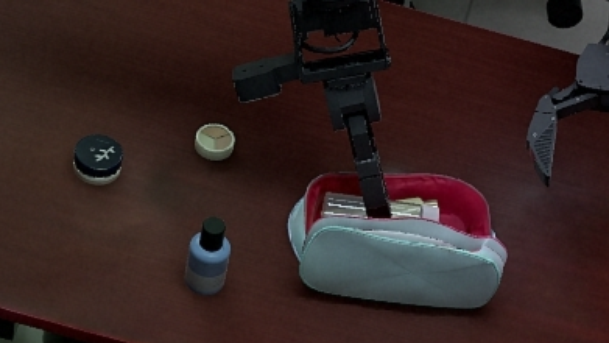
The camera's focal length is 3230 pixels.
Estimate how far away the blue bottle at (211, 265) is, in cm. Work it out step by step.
True size ≈ 4.5 cm
Endpoints: (186, 261), (227, 268)
Size in the image = √((227 - 186)² + (268 - 261)²) = 42 px
Distance from the camera = focal length · true size / size in the image = 3230 · 4.5 / 42 = 346.1 cm
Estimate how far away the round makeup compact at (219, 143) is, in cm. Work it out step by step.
True size ≈ 4.4 cm
Endpoints: (196, 138), (233, 146)
Size in the image = √((233 - 196)² + (146 - 138)²) = 38 px
Distance from the camera = focal length · true size / size in the image = 3230 · 4.4 / 38 = 374.0 cm
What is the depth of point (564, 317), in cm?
366.2
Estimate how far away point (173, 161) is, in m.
3.723
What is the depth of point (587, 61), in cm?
348.1
